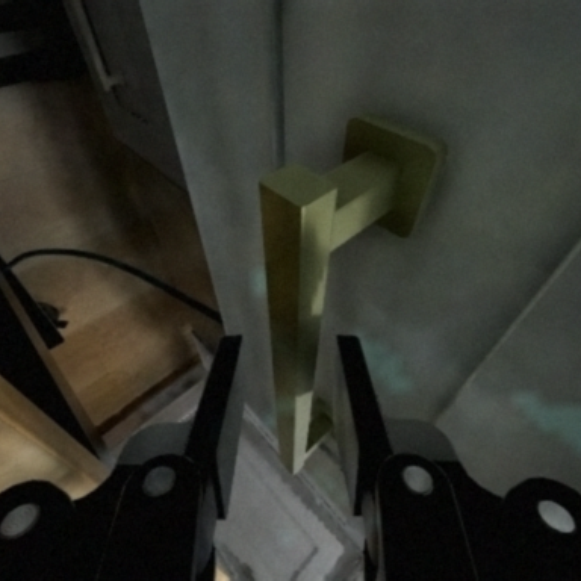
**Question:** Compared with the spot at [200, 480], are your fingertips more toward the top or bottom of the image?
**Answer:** Top.

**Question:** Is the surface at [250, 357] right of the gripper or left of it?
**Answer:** left

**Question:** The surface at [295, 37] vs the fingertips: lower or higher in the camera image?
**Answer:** Higher.

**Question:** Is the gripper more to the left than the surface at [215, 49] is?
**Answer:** No.

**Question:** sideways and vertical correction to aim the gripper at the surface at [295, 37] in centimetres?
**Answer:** 0.1 right and 7.7 up

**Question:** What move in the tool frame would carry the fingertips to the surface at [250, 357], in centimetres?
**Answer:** 2.4 left, 6.8 down and 8.5 forward

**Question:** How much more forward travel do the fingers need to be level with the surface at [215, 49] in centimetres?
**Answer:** 2.3

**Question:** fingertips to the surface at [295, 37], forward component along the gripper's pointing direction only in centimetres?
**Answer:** 0.7

